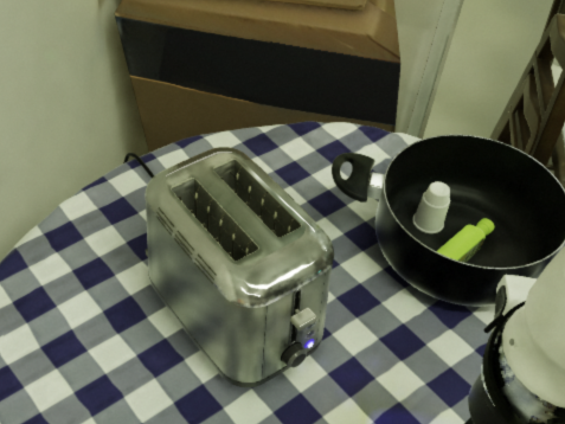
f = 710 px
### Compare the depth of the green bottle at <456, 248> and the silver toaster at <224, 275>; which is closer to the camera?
the silver toaster

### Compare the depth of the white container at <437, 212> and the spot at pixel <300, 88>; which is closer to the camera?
the white container at <437, 212>

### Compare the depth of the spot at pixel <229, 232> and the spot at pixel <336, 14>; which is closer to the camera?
the spot at pixel <229, 232>

